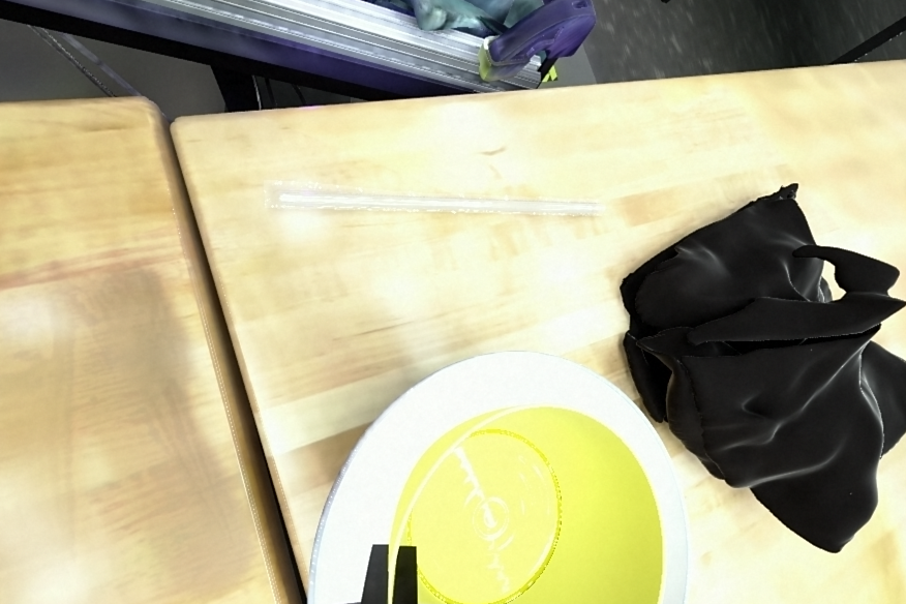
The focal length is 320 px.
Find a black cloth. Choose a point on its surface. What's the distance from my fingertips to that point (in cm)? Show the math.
Where the fingertips would meet: at (394, 574), depth ≈ 11.4 cm
Black cloth: at (761, 302), depth ≈ 20.6 cm
Ahead = object depth - fingertip depth = 20.6 - 11.4 = 9.2 cm
Right of the fingertips ≈ 23.4 cm
Down from the fingertips ≈ -11.1 cm
Straight-line distance = √(ahead² + right² + down²) = √(9.2² + 23.4² + (-11.1)²) = 27.5 cm
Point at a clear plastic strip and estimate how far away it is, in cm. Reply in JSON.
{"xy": [346, 197], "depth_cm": 19.6}
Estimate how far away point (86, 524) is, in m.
0.157
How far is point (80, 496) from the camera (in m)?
0.158
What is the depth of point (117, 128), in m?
0.175
